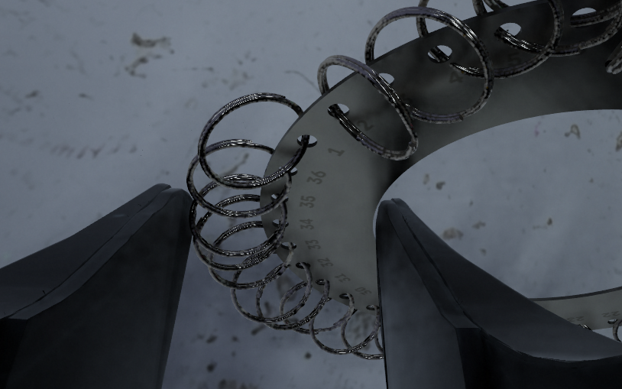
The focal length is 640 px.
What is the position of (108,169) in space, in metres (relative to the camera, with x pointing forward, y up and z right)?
(0.234, 0.009, -0.074)

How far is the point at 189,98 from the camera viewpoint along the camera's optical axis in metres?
0.247

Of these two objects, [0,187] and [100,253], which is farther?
[0,187]

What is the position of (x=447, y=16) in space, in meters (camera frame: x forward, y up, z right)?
(0.097, 0.027, 0.021)

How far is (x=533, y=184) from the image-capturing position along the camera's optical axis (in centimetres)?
26.9

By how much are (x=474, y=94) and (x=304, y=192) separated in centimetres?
4.7

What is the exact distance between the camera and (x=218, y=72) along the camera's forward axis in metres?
0.252

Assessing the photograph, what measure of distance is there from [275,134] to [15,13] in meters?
0.107

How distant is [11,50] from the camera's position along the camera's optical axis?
238 mm

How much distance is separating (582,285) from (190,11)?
0.643ft

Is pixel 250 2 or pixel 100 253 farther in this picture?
pixel 250 2

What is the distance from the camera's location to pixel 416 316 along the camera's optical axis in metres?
0.103

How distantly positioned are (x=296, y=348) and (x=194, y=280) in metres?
0.044

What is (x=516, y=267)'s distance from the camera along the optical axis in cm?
25.8

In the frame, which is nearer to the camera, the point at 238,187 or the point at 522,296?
the point at 522,296

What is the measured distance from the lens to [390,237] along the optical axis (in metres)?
0.130

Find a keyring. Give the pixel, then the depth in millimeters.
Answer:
(618, 66), 86 millimeters

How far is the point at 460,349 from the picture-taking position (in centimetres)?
7.8
